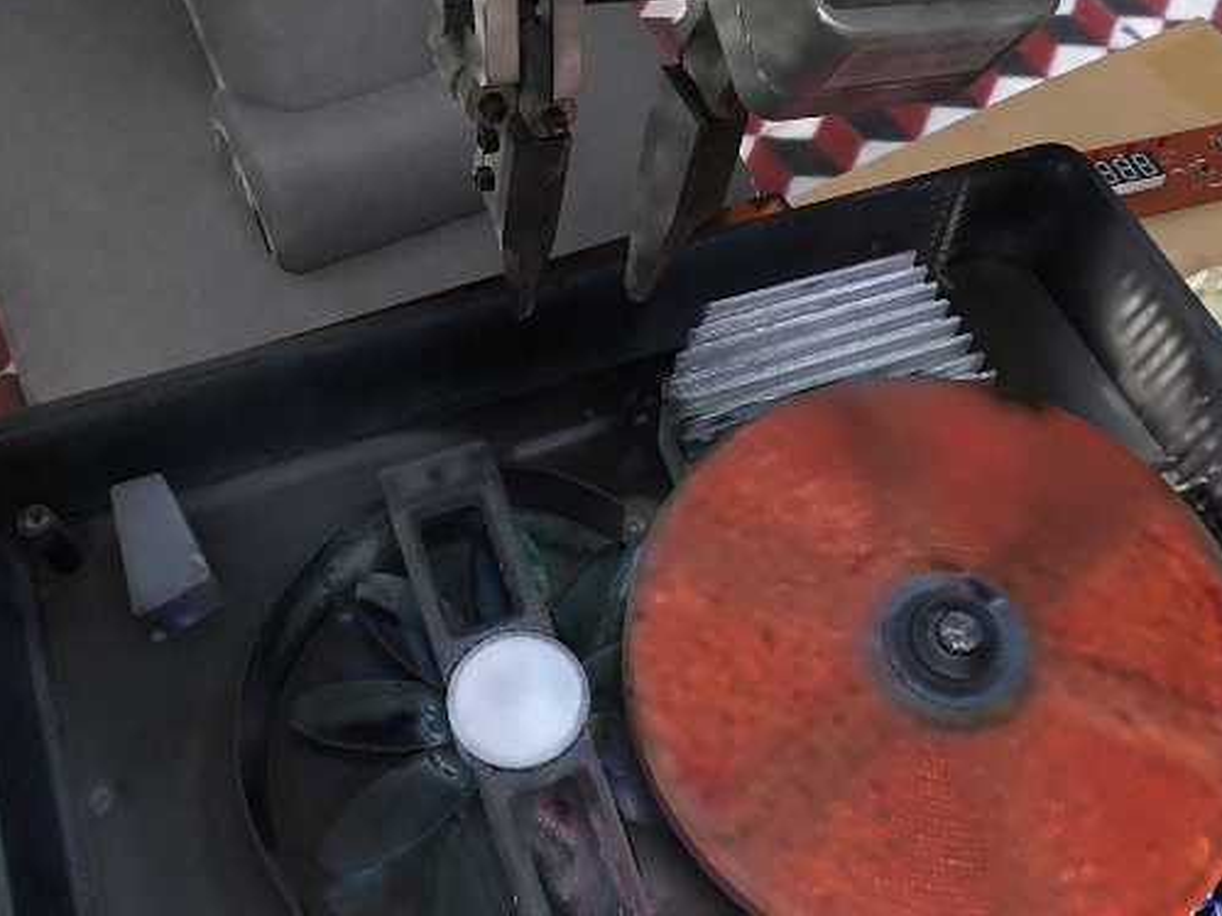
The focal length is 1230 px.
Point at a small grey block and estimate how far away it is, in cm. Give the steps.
Pixel: (175, 559)
Edge pixels: (118, 485), (188, 624)
Size in the image = √((188 - 118)² + (624 - 485)²) = 156 px
Actual size ≈ 4.2 cm
Distance from the camera = focal length × actual size / size in the image = 1230 × 4.2 / 156 = 33.1 cm
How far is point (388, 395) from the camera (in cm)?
35.4
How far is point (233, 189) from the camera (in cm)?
91.6
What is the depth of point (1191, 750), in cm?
30.1
